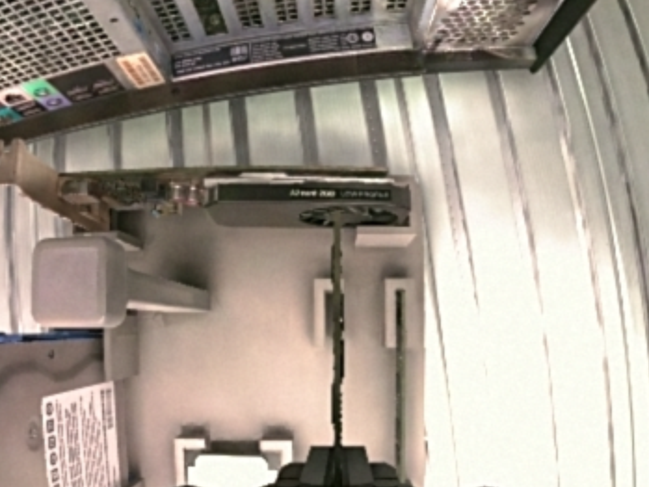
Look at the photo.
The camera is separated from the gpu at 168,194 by 0.248 m.
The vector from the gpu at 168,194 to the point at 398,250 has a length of 0.128 m.
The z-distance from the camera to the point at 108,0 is 0.215 m.
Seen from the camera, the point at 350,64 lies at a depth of 0.303 m.
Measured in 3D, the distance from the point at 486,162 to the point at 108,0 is 0.225 m.
